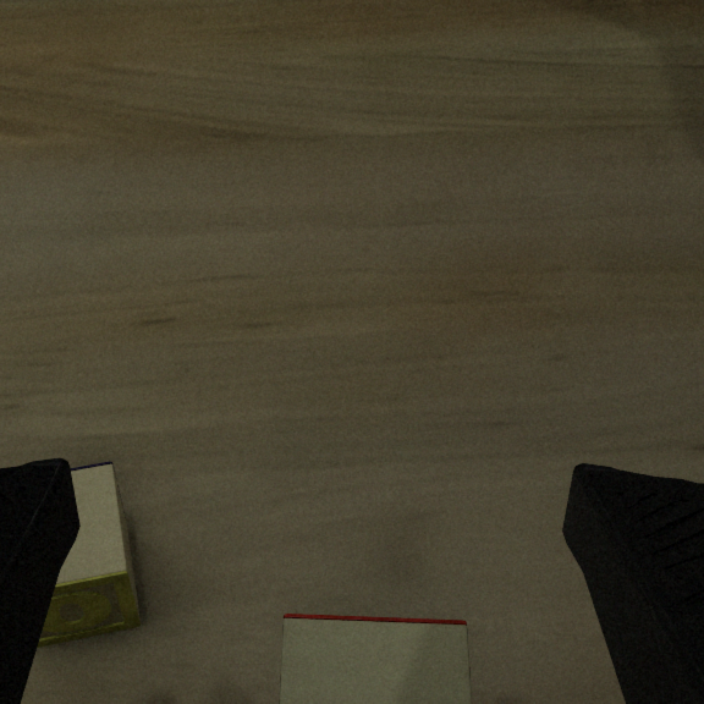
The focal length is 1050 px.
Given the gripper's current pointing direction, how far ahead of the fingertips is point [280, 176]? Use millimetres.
218 mm
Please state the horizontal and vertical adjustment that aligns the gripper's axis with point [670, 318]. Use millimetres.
Right by 108 mm, down by 67 mm
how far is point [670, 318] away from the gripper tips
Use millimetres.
207 mm
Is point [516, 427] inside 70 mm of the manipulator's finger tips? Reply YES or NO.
NO
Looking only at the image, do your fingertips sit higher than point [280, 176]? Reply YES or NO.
NO
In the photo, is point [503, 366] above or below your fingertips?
Above
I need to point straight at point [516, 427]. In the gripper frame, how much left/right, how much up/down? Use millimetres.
Right by 56 mm, down by 81 mm
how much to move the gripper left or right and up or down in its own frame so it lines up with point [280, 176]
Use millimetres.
Left by 13 mm, down by 42 mm
